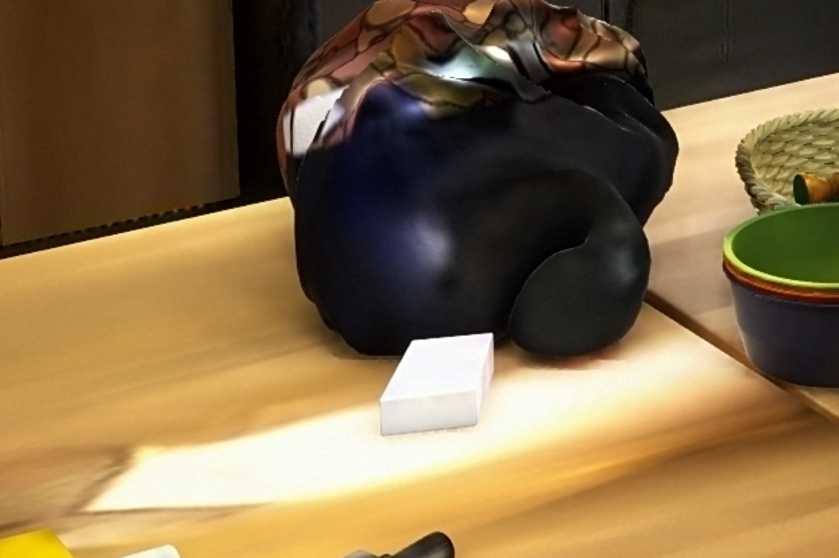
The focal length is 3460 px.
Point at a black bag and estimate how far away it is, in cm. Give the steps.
Pixel: (417, 123)
Opposite edges: (279, 165), (674, 171)
Size in the image = √((674 - 279)² + (171 - 165)²) = 395 px
Actual size ≈ 24.8 cm
Depth = focal length × actual size / size in the image = 3460 × 24.8 / 395 = 217.2 cm
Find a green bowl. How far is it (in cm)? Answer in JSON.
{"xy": [836, 239], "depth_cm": 204.5}
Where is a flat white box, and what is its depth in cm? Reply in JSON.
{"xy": [430, 392], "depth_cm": 192.9}
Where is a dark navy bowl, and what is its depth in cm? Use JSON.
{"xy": [826, 355], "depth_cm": 195.4}
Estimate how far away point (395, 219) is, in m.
2.002
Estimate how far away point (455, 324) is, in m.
2.012
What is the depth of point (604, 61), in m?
2.140
